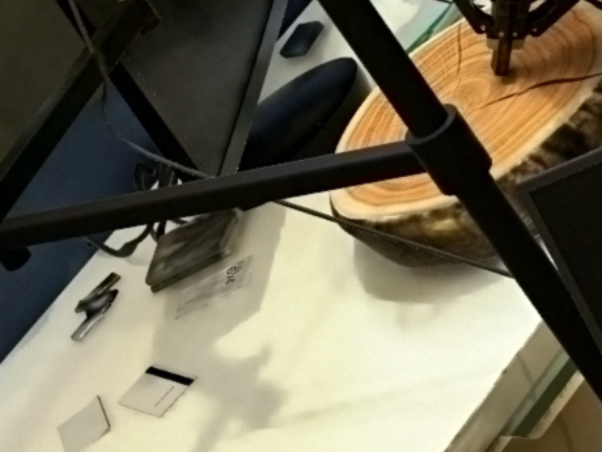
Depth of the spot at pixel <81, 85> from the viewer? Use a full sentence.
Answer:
The estimated depth of the spot at pixel <81, 85> from the camera is 2.5 m.
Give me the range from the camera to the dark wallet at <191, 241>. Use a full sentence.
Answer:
The distance from the camera to the dark wallet at <191, 241> is 2.9 m.
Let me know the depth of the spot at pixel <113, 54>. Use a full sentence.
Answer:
The distance from the camera to the spot at pixel <113, 54> is 2.5 m.
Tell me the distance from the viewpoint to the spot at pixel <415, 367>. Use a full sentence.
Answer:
Relative to the camera, the spot at pixel <415, 367> sits at a depth of 2.5 m.
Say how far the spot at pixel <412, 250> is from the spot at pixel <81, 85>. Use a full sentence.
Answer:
The direct distance between the spot at pixel <412, 250> and the spot at pixel <81, 85> works out to 0.3 m.
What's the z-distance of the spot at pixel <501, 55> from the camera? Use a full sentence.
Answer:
Relative to the camera, the spot at pixel <501, 55> sits at a depth of 2.7 m.
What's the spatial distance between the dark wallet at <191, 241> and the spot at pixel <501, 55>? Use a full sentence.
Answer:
Taking depth into account, the dark wallet at <191, 241> and the spot at pixel <501, 55> are 0.4 m apart.
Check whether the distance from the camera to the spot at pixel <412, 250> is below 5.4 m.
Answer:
Yep.
